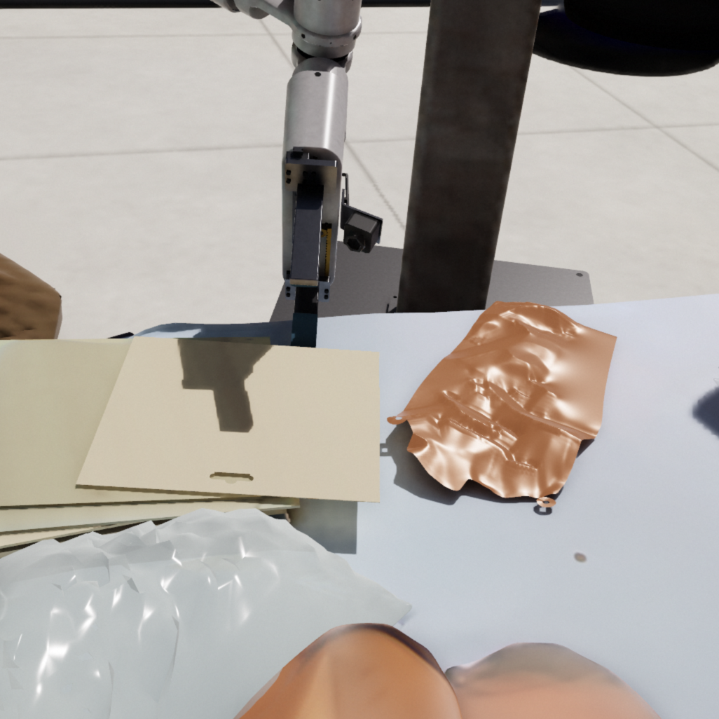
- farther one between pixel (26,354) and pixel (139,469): pixel (26,354)
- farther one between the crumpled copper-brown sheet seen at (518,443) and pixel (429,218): pixel (429,218)
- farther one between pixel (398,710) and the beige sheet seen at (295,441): beige sheet seen at (295,441)
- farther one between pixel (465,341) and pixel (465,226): pixel (465,226)
